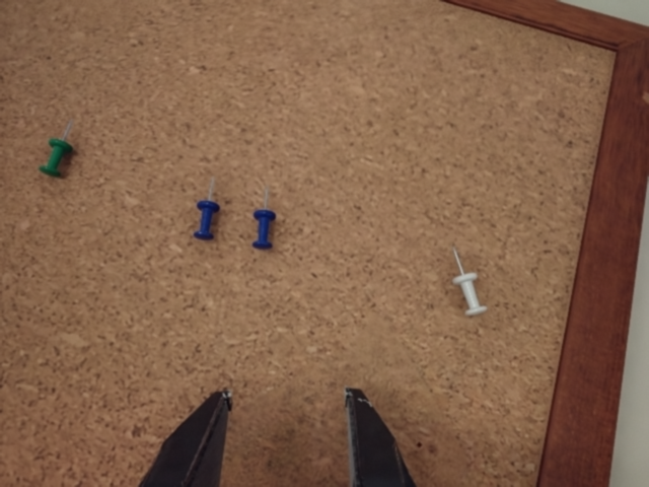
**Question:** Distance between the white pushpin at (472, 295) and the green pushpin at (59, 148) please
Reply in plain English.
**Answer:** approx 15.3 cm

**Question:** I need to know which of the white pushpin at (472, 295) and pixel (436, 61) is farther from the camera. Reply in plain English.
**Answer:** Pixel (436, 61), I'd say.

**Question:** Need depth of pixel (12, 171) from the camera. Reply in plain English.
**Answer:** 15.1 cm, roughly.

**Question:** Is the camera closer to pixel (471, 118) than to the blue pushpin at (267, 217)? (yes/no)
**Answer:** no

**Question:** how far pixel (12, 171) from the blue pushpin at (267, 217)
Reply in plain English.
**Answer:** About 9.8 cm apart.

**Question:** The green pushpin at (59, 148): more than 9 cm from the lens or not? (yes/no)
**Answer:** yes

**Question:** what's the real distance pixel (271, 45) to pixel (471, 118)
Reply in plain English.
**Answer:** ~8.9 cm

